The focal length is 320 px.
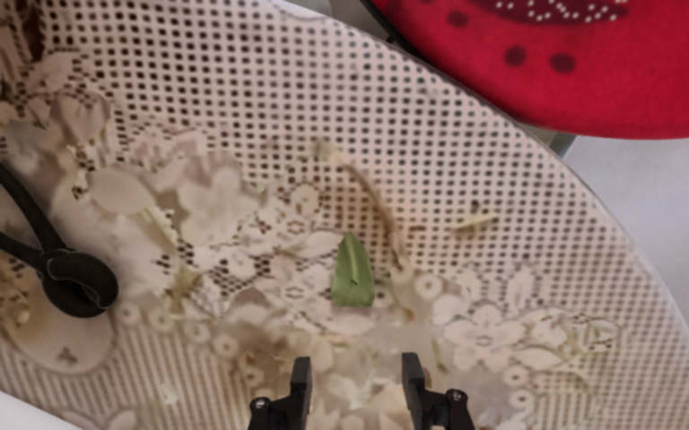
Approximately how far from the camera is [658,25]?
20.0cm

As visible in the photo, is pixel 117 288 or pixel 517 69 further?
pixel 117 288

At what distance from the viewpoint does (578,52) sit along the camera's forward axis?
0.668 feet

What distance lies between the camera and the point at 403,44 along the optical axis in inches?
8.84

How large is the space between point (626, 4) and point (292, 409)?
29.3cm

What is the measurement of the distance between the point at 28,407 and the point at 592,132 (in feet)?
1.585

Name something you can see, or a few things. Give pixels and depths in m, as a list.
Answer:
- black pliers (61,288): 0.221 m
- small pointed leaf (361,288): 0.238 m

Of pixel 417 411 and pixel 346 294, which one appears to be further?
pixel 346 294

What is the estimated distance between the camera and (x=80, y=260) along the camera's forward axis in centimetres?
22.0

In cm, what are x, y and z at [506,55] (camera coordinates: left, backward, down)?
(-10.2, -20.4, -10.1)

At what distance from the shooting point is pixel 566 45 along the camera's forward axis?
0.203 meters

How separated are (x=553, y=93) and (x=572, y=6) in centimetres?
5.0

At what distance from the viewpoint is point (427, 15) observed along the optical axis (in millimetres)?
198

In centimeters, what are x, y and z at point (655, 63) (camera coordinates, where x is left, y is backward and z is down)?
(-19.7, -20.5, -9.6)

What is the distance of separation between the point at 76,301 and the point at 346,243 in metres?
0.192

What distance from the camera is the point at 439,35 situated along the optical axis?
0.660ft

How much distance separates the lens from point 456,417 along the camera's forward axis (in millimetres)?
128

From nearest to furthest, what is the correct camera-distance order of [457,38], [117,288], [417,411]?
[417,411], [457,38], [117,288]
